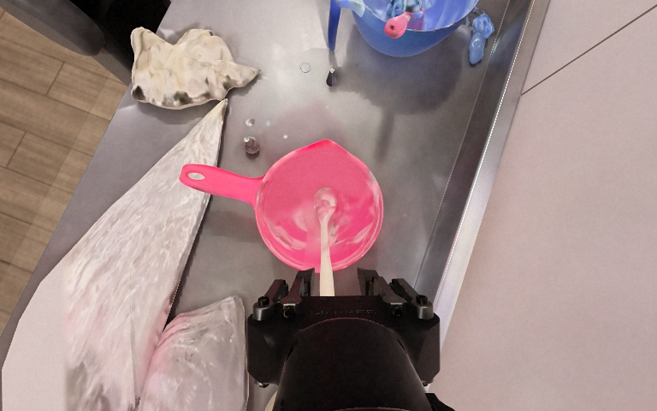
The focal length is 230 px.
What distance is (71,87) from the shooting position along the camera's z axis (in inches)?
48.96

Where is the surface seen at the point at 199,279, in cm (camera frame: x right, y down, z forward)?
(-20.5, 11.8, 36.0)

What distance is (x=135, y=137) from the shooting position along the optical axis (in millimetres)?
379

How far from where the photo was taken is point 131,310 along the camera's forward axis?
0.323 metres

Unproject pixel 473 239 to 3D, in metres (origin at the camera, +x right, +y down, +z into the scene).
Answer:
(0.196, 0.046, 0.305)

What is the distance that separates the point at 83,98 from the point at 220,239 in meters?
1.593

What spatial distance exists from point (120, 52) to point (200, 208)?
437 mm

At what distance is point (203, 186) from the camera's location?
296 mm

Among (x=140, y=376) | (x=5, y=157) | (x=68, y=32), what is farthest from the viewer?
(x=5, y=157)

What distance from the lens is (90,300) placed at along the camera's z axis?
0.327 m

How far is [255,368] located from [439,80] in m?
0.485

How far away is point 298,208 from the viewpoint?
1.223 feet

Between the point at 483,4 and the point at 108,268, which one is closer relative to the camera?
the point at 108,268

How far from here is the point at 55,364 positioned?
12.59 inches

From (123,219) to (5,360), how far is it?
26.1 centimetres

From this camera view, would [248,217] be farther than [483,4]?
No

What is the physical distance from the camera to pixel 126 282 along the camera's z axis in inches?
12.84
